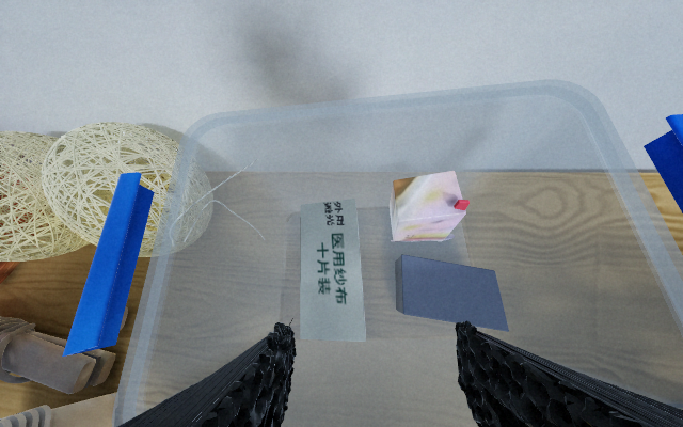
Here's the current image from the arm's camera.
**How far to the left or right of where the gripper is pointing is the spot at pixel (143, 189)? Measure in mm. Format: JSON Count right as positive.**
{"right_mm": -125}

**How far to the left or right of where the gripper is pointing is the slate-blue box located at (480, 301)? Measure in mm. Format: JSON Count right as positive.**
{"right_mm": 99}

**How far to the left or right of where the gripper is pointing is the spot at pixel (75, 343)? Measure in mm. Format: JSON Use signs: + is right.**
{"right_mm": -117}

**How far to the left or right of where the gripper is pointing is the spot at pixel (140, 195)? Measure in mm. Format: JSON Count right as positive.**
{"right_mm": -125}

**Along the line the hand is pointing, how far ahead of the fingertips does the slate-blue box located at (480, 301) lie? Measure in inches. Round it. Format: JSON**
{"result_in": 4}

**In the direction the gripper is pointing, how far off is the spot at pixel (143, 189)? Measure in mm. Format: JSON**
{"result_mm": 62}

